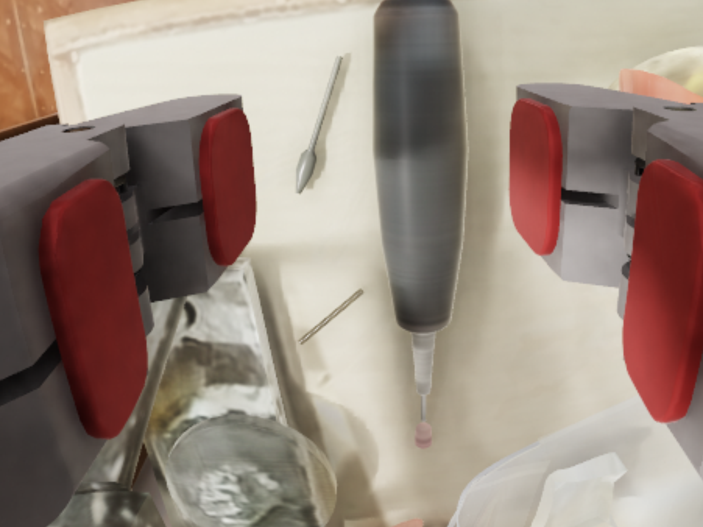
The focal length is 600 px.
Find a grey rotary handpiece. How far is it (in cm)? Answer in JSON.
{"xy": [427, 44], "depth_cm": 17.1}
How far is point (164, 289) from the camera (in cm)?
11.0
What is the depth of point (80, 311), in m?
0.06
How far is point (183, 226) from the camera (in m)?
0.11
